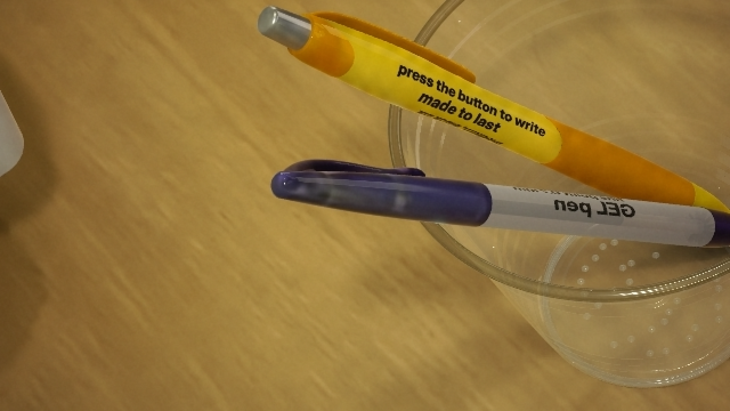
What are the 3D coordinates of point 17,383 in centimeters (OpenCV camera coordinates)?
(-8.2, 4.2, 64.6)

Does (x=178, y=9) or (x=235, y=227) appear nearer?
(x=235, y=227)

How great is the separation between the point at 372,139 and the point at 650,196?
0.280 ft

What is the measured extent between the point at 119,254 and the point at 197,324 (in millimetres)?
31

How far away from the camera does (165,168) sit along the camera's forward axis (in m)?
0.675

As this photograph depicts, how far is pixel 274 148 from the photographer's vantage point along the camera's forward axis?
0.672m

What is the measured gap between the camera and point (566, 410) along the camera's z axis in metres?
0.615

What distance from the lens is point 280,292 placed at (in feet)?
2.124

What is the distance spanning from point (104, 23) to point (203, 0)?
1.04 inches

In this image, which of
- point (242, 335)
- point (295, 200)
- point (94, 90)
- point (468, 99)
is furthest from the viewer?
point (94, 90)

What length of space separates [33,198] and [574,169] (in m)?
0.150

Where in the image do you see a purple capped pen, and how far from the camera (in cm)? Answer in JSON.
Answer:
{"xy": [460, 198], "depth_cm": 55.4}

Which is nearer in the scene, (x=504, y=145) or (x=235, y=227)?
(x=504, y=145)

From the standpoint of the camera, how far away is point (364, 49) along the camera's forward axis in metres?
0.560

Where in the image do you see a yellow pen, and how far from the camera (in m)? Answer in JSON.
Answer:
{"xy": [419, 74], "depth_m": 0.568}

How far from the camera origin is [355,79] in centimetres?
56.2

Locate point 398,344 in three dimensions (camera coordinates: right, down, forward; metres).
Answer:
(0.008, 0.032, 0.633)

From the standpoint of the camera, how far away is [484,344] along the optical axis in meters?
0.629

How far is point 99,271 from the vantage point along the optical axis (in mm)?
661
